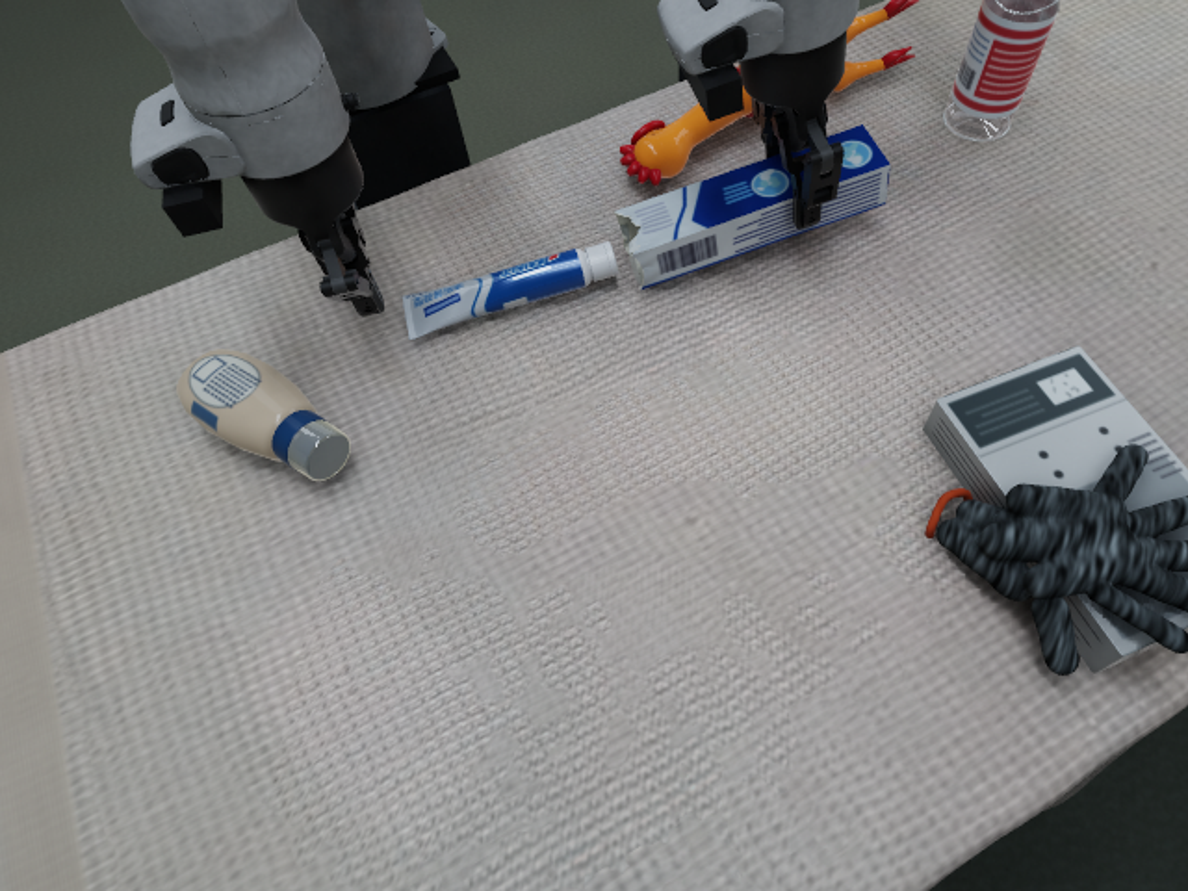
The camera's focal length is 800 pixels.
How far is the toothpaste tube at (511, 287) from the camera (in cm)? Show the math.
Physical span ≈ 16.2 cm
Endpoints: (406, 317), (590, 266)
Span in pixels = √((590 - 406)² + (317 - 266)²) = 191 px
Distance = focal length · physical span / span in pixels = 800 · 16.2 / 191 = 67.9 cm
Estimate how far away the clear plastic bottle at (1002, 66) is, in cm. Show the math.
Physical span ≈ 6.2 cm
Endpoints: (965, 53), (1031, 76)
Span in pixels = √((1031 - 965)² + (76 - 53)²) = 70 px
Distance = focal length · physical span / span in pixels = 800 · 6.2 / 70 = 70.9 cm
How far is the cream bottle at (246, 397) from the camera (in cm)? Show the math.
Physical span ≈ 6.7 cm
Endpoints: (217, 435), (272, 366)
Span in pixels = √((272 - 217)² + (435 - 366)²) = 88 px
Distance = focal length · physical span / span in pixels = 800 · 6.7 / 88 = 60.9 cm
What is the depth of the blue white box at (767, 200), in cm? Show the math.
Physical span ≈ 22.5 cm
Endpoints: (627, 250), (886, 159)
Span in pixels = √((886 - 627)² + (250 - 159)²) = 275 px
Distance = focal length · physical span / span in pixels = 800 · 22.5 / 275 = 65.5 cm
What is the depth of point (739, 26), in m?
0.51
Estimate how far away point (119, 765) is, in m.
0.52
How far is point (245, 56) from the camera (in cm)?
44.1
